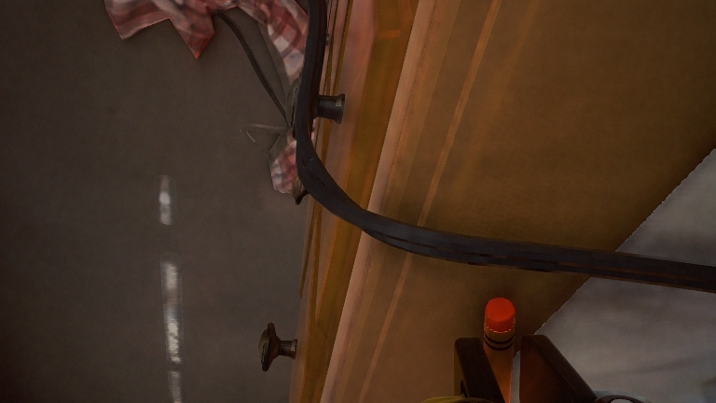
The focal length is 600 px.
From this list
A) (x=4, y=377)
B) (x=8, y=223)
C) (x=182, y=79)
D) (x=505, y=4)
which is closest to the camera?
(x=505, y=4)

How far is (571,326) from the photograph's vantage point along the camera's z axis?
6.50 inches

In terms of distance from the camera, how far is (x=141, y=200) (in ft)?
3.717

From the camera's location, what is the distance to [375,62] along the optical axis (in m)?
0.166

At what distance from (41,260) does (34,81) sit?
18.04 inches

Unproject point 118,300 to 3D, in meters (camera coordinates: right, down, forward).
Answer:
(-0.540, 0.224, 1.347)

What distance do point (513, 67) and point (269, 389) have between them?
162.0cm

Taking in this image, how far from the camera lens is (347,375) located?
0.192 meters

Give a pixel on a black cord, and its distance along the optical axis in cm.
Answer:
[375,224], 12.7 cm

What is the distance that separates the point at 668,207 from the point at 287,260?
115.0cm

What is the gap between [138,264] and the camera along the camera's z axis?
126.1 cm

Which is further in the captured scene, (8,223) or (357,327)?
(8,223)

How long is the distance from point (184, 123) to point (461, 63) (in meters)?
0.957

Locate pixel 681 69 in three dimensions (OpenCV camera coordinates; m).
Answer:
(0.061, -0.025, 0.113)

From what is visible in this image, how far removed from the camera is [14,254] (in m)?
1.237

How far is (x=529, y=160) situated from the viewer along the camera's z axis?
12.8 centimetres

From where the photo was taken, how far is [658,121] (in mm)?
121
